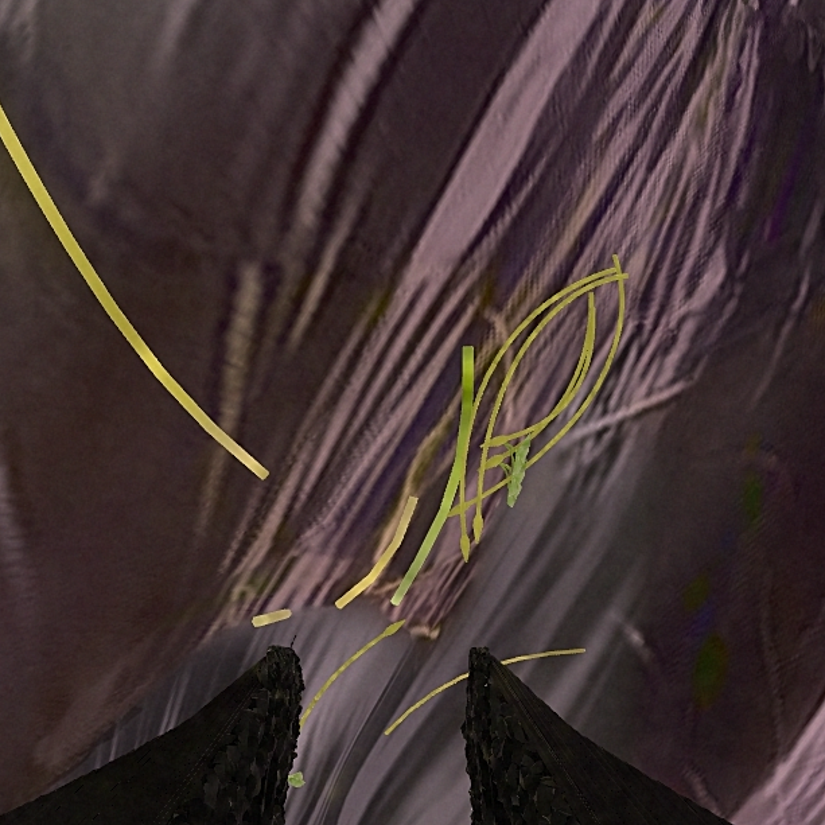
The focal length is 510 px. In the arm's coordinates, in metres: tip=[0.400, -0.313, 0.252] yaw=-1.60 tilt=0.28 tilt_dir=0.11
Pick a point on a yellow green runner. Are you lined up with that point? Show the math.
Yellow green runner: at (478, 521)
Where the gripper would land: (403, 487)
Gap right in the picture ≈ 0.056 m
Gap up in the picture ≈ -0.021 m
Picture right, in the arm's axes = (cos(yaw), sin(yaw)) = (cos(-1.60), sin(-1.60)) = (-0.029, -1.000)
Picture up, in the arm's axes = (-sin(yaw), cos(yaw)) = (1.000, -0.029)
Move = gap right × picture right + gap up × picture up = 0.056 × (-0.029, -1.000) + (-0.021) × (1.000, -0.029) = (-0.023, -0.055) m
Goal = tip + move = (0.400, -0.313) + (-0.023, -0.055) = (0.377, -0.368) m
Distance to move = √((-0.023)² + (-0.055)²) = 0.060 m
Lined up (within 0.02 m)? 0.060 ≥ 0.02, so no
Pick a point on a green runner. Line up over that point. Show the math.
Green runner: at (466, 380)
Where the gripper would land: (403, 487)
Gap right in the picture ≈ 0.043 m
Gap up in the picture ≈ 0.079 m
Picture right, in the arm's axes = (cos(yaw), sin(yaw)) = (cos(-1.60), sin(-1.60)) = (-0.029, -1.000)
Picture up, in the arm's axes = (-sin(yaw), cos(yaw)) = (1.000, -0.029)
Move = gap right × picture right + gap up × picture up = 0.043 × (-0.029, -1.000) + 0.079 × (1.000, -0.029) = (0.078, -0.045) m
Goal = tip + move = (0.400, -0.313) + (0.078, -0.045) = (0.478, -0.358) m
Distance to move = √(0.078² + (-0.045)²) = 0.090 m
Lined up to begin with (within 0.02 m)? 0.090 ≥ 0.02, so no
